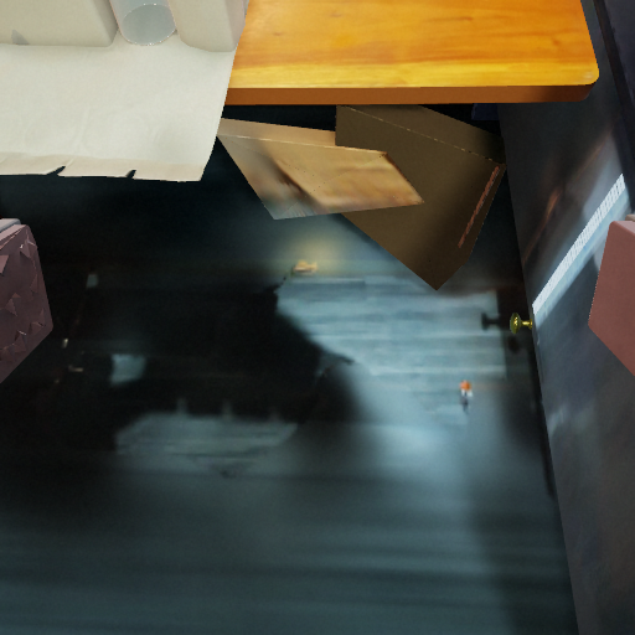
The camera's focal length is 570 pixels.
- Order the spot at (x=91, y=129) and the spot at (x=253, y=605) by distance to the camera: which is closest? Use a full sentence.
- In the comparison between the spot at (x=91, y=129) and the spot at (x=253, y=605), the closer to the camera is the spot at (x=91, y=129).
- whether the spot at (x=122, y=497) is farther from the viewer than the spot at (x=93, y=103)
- Yes.
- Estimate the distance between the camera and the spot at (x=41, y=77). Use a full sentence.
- The distance from the camera to the spot at (x=41, y=77) is 18.1 inches.
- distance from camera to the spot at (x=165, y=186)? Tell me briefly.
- The depth of the spot at (x=165, y=186) is 37.2 inches.
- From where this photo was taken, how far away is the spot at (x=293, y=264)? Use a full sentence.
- The distance from the camera to the spot at (x=293, y=264) is 34.6 inches.
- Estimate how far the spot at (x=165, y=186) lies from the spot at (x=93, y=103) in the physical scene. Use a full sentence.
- Going straight from the spot at (x=93, y=103) to the spot at (x=165, y=186) covers 20.0 inches.
